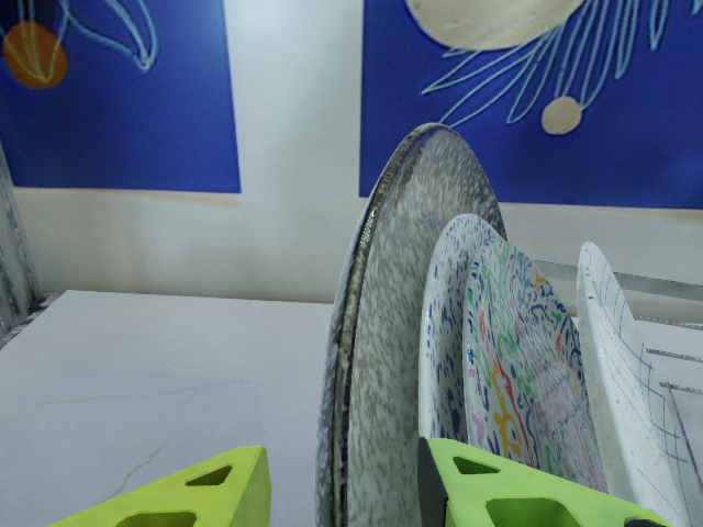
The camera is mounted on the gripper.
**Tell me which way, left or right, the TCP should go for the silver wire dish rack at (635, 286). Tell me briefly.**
Right for the silver wire dish rack at (635, 286).

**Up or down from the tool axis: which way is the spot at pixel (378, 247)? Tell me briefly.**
Move the gripper up.

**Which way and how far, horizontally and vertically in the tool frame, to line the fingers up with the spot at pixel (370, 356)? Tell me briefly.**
Move the gripper 0.8 centimetres right and 1.3 centimetres down.

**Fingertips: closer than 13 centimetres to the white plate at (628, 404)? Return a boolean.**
false

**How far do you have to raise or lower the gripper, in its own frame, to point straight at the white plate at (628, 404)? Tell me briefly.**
Move the gripper 7.5 centimetres down.

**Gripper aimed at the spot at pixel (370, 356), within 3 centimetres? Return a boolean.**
true

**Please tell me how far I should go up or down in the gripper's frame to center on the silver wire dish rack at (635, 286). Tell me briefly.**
It's 12.6 centimetres down in the gripper's frame.

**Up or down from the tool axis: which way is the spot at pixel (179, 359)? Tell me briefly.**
You'd move down.

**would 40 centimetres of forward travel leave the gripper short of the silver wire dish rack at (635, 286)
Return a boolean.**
false

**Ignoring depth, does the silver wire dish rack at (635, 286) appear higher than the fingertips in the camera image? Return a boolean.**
True.

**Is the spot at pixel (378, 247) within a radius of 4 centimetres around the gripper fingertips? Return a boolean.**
false

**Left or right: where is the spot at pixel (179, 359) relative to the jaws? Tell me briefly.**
Going by the photo, left.

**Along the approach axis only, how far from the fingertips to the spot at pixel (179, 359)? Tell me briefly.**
Around 34.1 centimetres to go.

